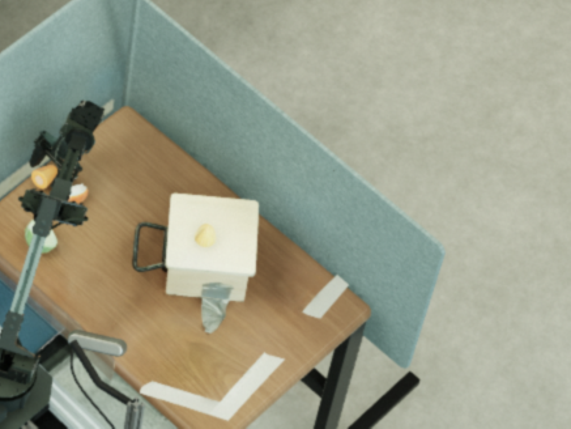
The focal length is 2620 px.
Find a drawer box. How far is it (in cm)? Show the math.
Position in the image: (208, 274)
Edge pixels: (205, 331), (215, 197)
Span in the image = sqrt((215 - 205)**2 + (331 - 197)**2) = 134 px
Real span ~ 22.6 cm
Depth = focal length * real span / span in the image = 2620 * 22.6 / 134 = 441.9 cm
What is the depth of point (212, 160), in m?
4.549
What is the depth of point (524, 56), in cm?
561.0
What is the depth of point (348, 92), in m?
5.509
